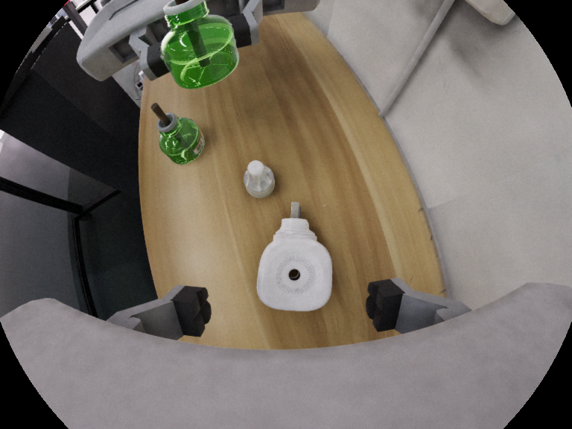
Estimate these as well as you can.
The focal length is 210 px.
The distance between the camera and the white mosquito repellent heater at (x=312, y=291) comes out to 5.7 inches.
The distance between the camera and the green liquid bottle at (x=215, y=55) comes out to 3.3 inches.
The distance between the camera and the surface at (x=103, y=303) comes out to 31.2 inches.
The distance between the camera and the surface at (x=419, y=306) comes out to 2.4 inches.
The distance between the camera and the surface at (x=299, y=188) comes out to 8.0 inches.
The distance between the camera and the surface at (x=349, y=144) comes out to 8.4 inches.
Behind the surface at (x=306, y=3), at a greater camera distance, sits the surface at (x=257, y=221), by 3.7 inches.
